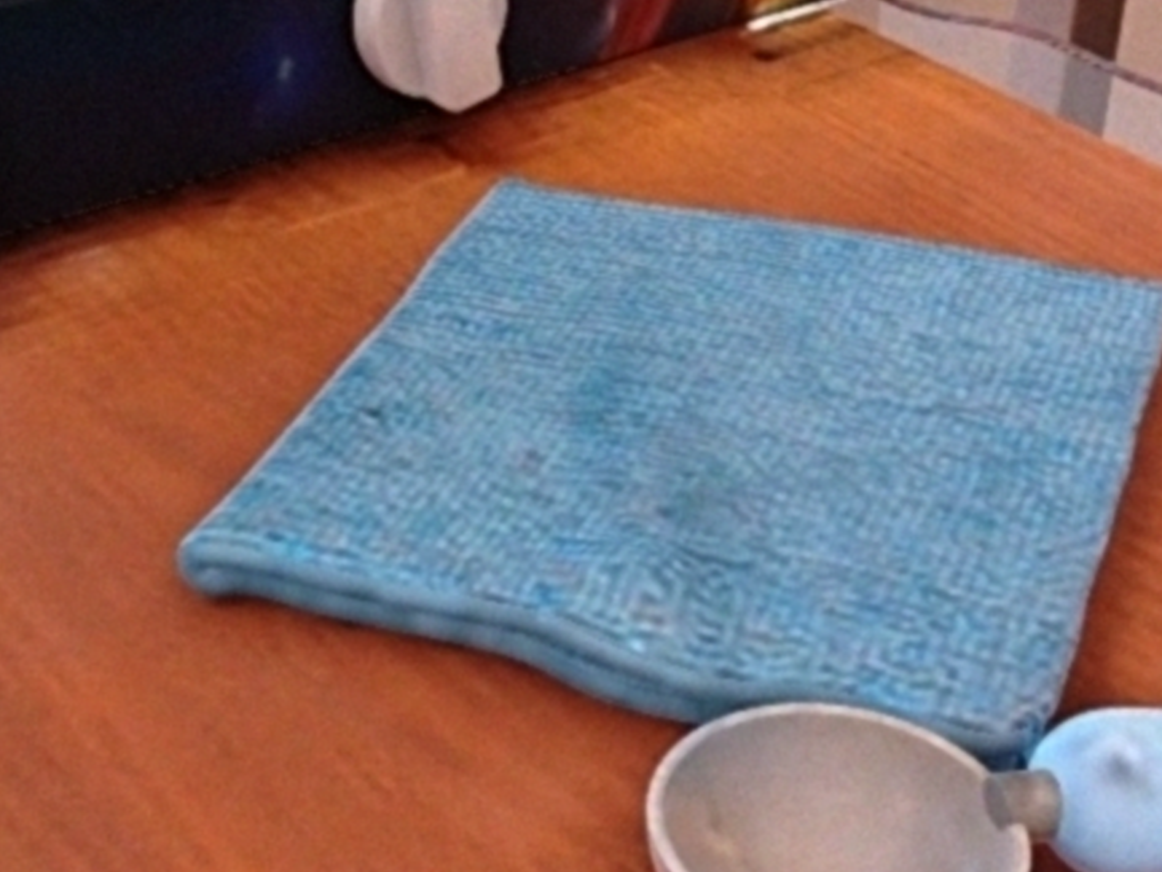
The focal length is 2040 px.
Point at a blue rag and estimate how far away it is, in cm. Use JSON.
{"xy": [709, 508], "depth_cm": 24.3}
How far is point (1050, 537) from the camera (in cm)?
24.1
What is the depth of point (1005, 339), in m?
0.275
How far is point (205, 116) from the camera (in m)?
0.314
